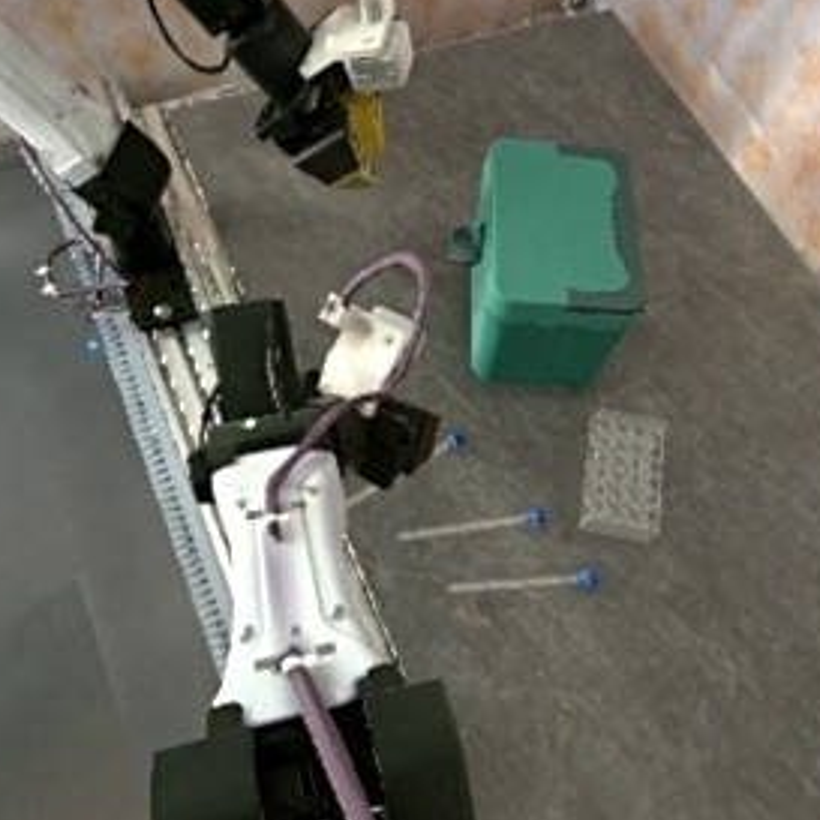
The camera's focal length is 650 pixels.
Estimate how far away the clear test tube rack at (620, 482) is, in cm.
73.5
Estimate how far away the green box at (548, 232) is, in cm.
67.4
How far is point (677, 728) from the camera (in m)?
0.637
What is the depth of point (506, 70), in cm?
93.7
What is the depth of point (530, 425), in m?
0.740
